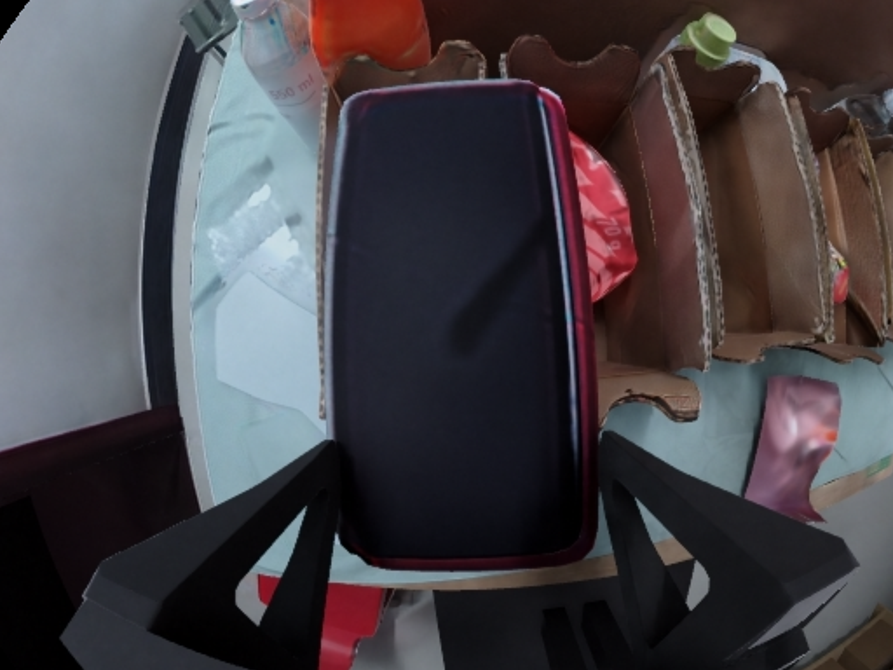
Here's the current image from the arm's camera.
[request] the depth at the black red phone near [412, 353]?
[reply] About 11.2 centimeters from the camera.
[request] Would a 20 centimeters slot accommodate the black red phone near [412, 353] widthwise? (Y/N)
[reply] Y.
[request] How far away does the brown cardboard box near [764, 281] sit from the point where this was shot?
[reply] About 25.7 centimeters from the camera.
